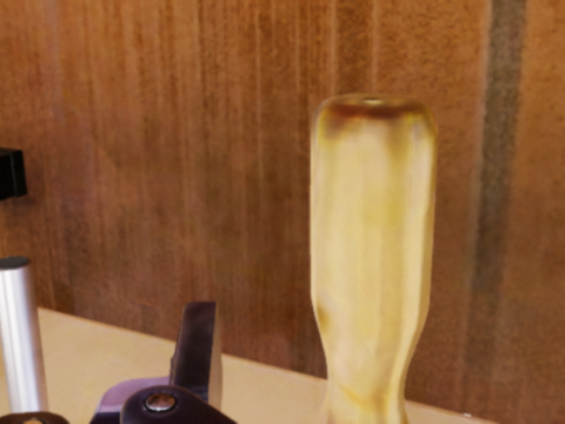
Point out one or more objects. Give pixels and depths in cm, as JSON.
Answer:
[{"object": "foosball rod handle", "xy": [377, 324], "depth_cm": 20.9}]

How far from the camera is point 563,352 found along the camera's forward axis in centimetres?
103.7

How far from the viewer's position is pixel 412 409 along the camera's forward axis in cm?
52.1

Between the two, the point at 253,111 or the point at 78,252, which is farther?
the point at 78,252

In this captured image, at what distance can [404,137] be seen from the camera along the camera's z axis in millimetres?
193

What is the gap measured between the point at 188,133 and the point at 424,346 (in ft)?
1.667

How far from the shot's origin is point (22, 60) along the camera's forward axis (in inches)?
52.81

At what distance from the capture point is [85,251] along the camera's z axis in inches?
55.28

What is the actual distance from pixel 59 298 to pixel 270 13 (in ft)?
2.421

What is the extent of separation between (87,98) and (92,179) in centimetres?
14.9

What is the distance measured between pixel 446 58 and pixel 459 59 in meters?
0.018

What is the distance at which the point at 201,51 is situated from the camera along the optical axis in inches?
45.88

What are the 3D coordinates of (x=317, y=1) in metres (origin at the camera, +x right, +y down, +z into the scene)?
(0.050, -0.300, 1.056)

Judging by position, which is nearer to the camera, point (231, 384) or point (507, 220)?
point (231, 384)

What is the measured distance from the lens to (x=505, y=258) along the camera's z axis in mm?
1036

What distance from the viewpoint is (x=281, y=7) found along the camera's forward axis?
108.3cm

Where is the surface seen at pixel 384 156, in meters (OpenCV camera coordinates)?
(0.027, -0.015, 0.194)
